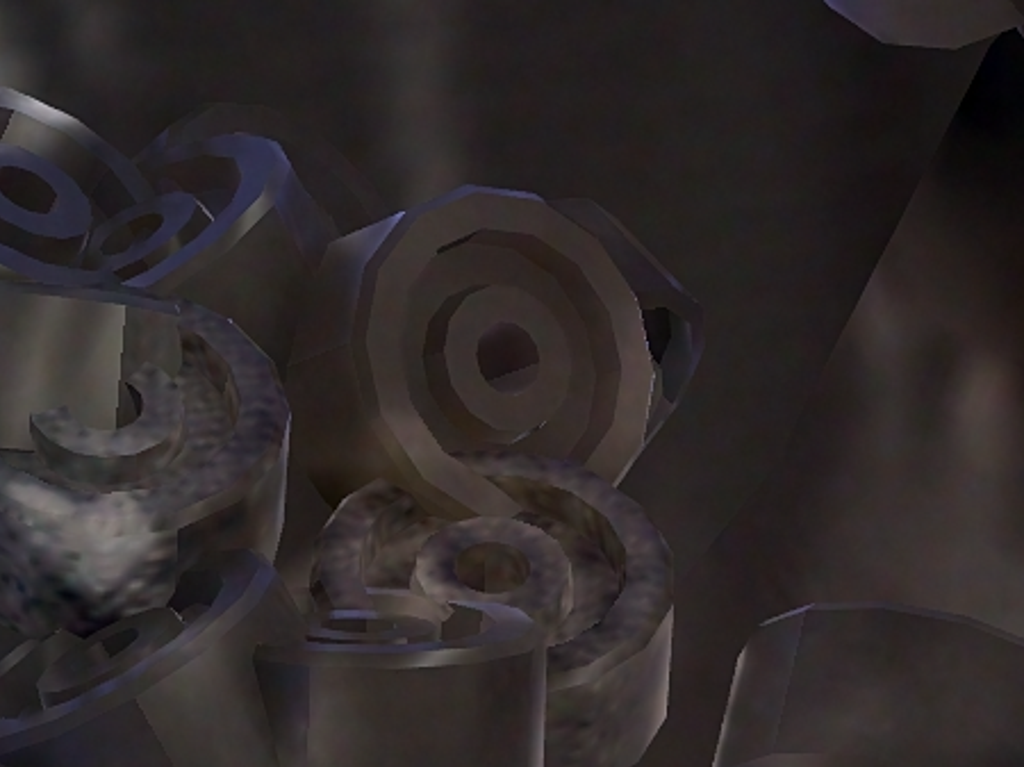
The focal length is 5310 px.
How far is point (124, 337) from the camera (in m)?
0.411
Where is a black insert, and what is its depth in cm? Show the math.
Location: (610, 592)
Opposite edges: (373, 482), (666, 695)
Size in the image = sqrt((666 - 373)**2 + (695 - 482)**2) = 362 px
Physical size ~ 2.9 cm
Distance = focal length * physical size / size in the image = 5310 * 2.9 / 362 = 42.5 cm
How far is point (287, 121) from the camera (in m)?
0.453
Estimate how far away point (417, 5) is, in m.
0.445
